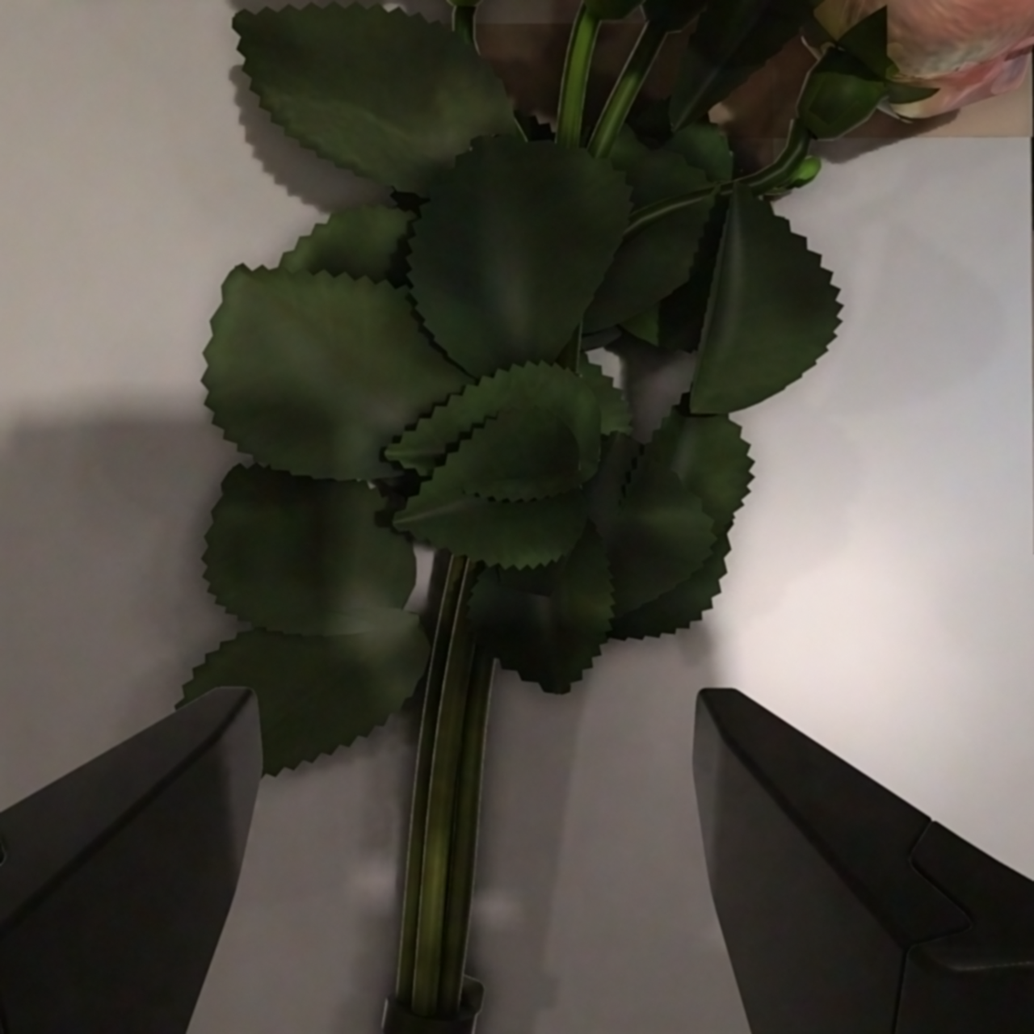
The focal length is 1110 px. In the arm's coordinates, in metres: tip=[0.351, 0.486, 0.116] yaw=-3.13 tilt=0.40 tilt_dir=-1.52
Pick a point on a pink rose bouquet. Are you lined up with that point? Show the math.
Pink rose bouquet: pixel (519, 436)
Going straight down, the gripper lands at: (503, 653)
Gap right in the image ≈ 0.003 m
Gap up in the image ≈ 0.039 m
Image right, in the arm's axes = (cos(yaw), sin(yaw)) = (cos(-3.13), sin(-3.13)) = (-1.000, -0.012)
Image up, in the arm's axes = (-sin(yaw), cos(yaw)) = (0.012, -1.000)
Move = gap right × image right + gap up × image up = 0.003 × (-1.000, -0.012) + 0.039 × (0.012, -1.000) = (-0.003, -0.039) m
Goal = tip + move = (0.351, 0.486) + (-0.003, -0.039) = (0.348, 0.447) m
Distance to move = √((-0.003)² + (-0.039)²) = 0.039 m
Lined up (within 0.02 m)? 0.039 ≥ 0.02, so no
